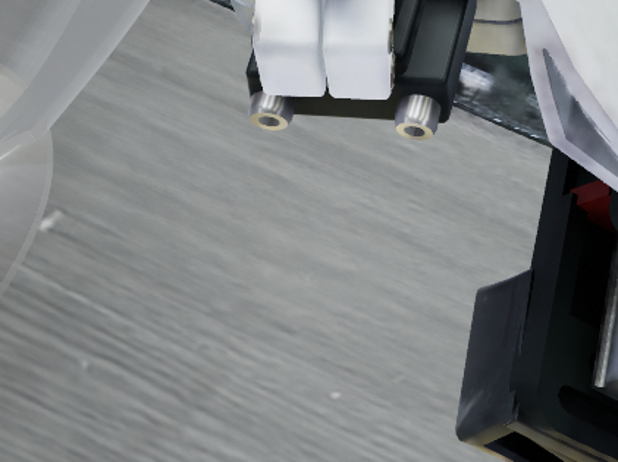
In this image, the depth of the point at 480,93 is roughly 36.0 in.
From where the picture was taken, the point at 281,19 is about 12.5 in away.
In this image, the depth of the point at 248,233 is roughly 35.4 in.
The depth at the point at 148,41 is 37.2 in.
